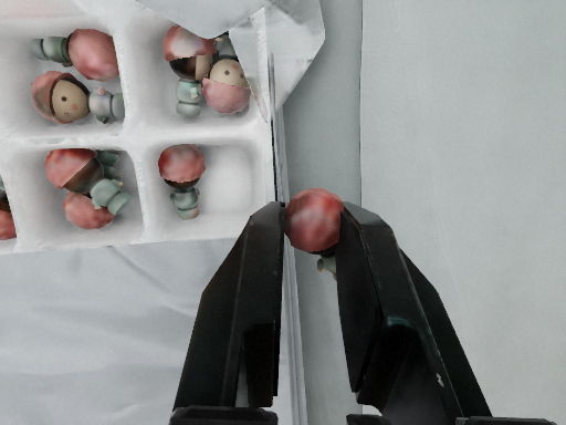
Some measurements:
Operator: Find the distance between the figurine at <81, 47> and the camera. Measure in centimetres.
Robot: 12.1 centimetres
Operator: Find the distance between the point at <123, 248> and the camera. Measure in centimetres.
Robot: 13.2 centimetres
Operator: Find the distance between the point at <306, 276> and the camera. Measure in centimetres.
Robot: 17.2 centimetres
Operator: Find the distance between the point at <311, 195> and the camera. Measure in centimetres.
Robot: 9.7 centimetres
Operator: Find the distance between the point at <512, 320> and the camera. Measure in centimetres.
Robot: 18.5 centimetres
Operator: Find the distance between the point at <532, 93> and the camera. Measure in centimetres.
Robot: 15.4 centimetres
